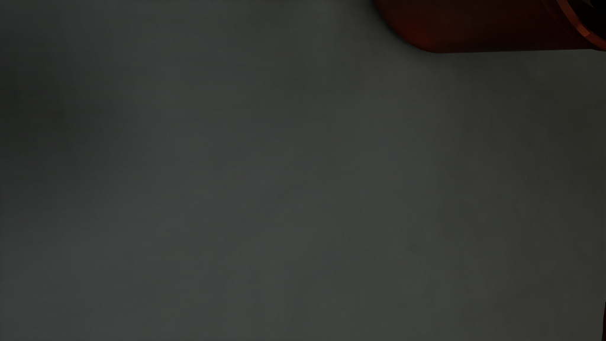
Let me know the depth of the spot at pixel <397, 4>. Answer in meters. Estimated at 0.285 meters.
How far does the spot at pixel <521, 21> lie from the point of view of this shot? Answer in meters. I'd say 0.239 meters.
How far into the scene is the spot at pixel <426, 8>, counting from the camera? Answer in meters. It's about 0.272 meters away.
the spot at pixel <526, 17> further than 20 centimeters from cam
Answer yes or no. Yes
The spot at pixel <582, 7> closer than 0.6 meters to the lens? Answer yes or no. Yes
